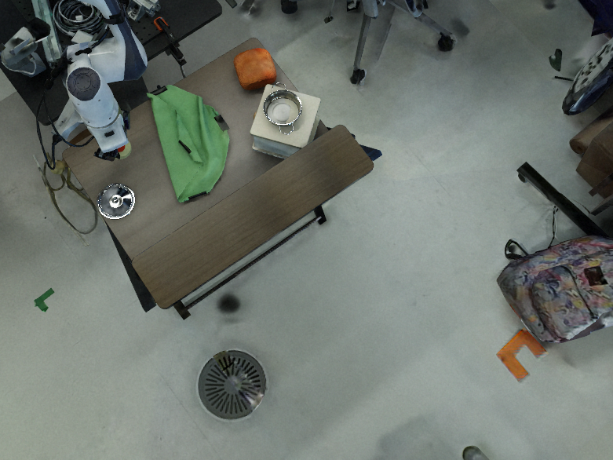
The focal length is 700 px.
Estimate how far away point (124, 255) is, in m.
2.005
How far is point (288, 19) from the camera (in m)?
2.826
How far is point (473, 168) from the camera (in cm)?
267.6
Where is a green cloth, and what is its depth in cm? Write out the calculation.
Position in the image: (191, 130)
Edge pixels: (161, 147), (229, 128)
Span in pixels = √((229 - 161)² + (147 - 128)²) = 71 px
Actual span ≈ 18.9 cm
Distance = focal length × actual span / span in pixels = 700 × 18.9 / 71 = 186.3 cm
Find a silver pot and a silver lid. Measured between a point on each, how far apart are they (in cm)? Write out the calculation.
Silver pot: pixel (280, 115), depth ≈ 179.7 cm
Silver lid: pixel (108, 202), depth ≈ 181.8 cm
Difference in the image plane ≈ 50.2 cm
Depth difference = 181.8 - 179.7 = 2.1 cm
Distance = √(difference in the image plane² + depth difference²) = √(50.2² + 2.1²) = 50.2 cm
